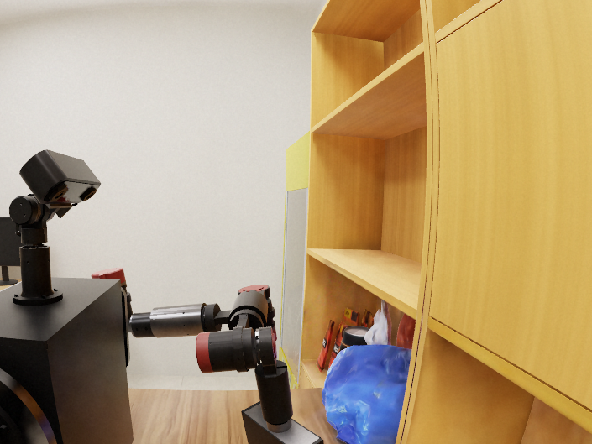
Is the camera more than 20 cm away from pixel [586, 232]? yes
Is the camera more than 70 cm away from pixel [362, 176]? yes
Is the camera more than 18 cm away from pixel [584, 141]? yes
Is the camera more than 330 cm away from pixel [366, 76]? no
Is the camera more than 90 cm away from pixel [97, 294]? no
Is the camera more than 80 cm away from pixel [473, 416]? no
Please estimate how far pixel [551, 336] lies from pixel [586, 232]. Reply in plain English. It's about 10.8 cm.
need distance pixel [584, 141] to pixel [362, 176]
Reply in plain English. About 119.1 cm, straight-line.
